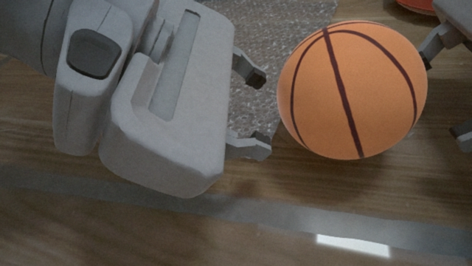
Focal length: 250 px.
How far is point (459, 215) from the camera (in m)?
0.192
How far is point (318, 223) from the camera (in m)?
0.204
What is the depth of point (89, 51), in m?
0.129
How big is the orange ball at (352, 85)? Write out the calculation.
Actual size ≈ 10.4 cm
Opposite edges: (352, 20), (352, 159)
Size in the image = 159 - 20 = 139 px
